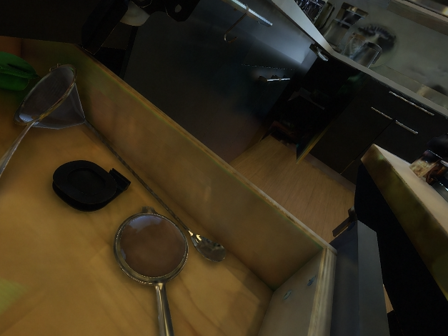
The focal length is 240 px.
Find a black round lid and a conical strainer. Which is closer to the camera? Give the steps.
Black round lid: at (73, 183), depth: about 25.0 cm
Conical strainer: at (63, 106), depth: about 29.2 cm
Comparison: 25.0 < 29.2
Answer: black round lid
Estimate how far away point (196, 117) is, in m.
0.663
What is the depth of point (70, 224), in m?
0.226
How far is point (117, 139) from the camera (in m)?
0.337
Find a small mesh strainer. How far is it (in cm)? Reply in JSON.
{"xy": [137, 244], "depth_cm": 21.9}
